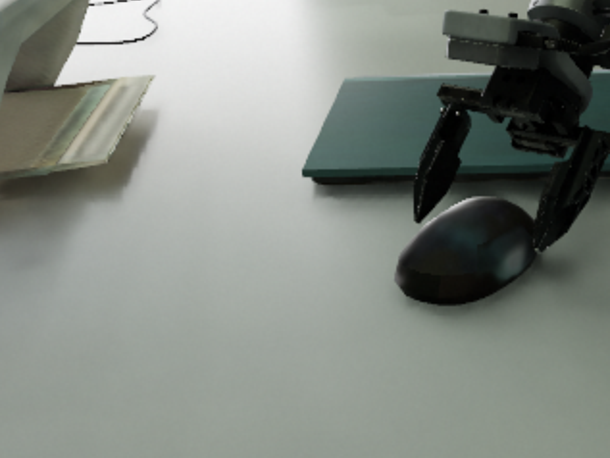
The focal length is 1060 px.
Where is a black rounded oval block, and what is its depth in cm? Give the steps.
Position in the image: (497, 241)
Edges: (440, 215), (493, 294)
Apparent span = √((493 − 440)² + (294 − 215)²) = 95 px
Real span ≈ 5.6 cm
Depth = focal length × real span / apparent span = 1060 × 5.6 / 95 = 62.5 cm
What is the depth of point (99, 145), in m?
0.781
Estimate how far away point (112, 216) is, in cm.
72.8
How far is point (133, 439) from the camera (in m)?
0.473
